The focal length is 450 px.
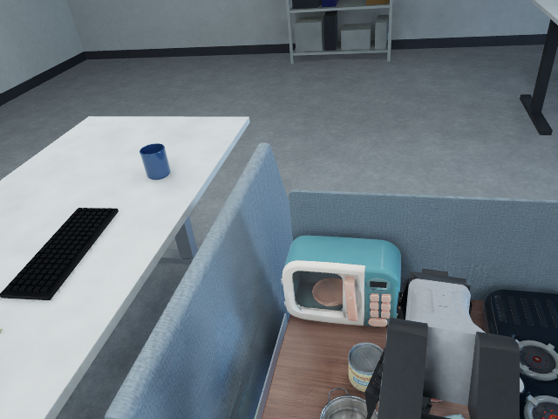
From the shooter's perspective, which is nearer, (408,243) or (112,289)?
(408,243)

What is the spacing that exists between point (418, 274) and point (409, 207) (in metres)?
0.34

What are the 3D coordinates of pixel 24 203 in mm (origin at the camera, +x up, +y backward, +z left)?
(18, -1412, 800)

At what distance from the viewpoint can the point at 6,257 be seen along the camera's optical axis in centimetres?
118.8

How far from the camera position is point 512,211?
0.83 m

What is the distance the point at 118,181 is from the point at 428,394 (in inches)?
51.98

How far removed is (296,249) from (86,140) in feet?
4.06

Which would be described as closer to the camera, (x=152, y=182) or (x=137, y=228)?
(x=137, y=228)

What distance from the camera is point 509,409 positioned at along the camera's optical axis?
0.30 meters

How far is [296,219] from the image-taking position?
947 mm

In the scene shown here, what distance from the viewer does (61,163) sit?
162.7 cm

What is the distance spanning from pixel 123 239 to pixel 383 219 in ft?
2.29

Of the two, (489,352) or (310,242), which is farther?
(310,242)

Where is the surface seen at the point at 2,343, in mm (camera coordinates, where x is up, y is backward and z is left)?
(-280, -938, 579)

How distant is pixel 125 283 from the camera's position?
3.471ft

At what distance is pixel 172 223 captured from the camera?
1.25 meters

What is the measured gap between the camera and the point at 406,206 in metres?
0.87

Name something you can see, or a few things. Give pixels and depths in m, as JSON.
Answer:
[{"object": "mug", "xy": [152, 155], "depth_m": 1.405}, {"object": "black keyboard", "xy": [52, 275], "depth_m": 1.083}]
